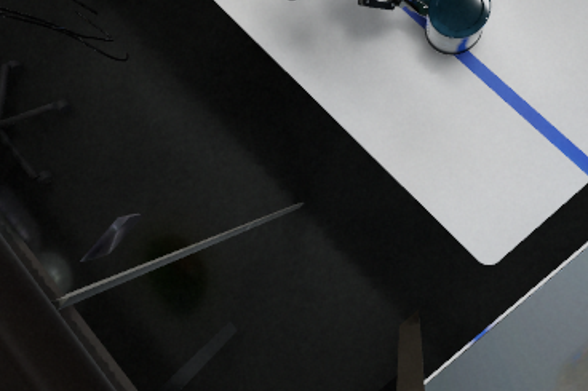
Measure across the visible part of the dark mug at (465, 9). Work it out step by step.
True span ≈ 10.9 cm
Edge pixels: (425, 26), (490, 0)
Span in pixels = sqrt((490 - 425)^2 + (26 - 0)^2) = 70 px
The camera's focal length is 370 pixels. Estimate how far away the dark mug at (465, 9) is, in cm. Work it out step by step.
Depth = focal length * true span / span in pixels = 370 * 10.9 / 70 = 57.6 cm
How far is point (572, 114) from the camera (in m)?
0.631
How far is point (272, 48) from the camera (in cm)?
74.7
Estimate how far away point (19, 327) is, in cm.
33.0
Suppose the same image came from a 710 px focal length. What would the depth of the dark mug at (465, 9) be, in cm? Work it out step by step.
Depth = focal length * true span / span in pixels = 710 * 10.9 / 70 = 110.6 cm
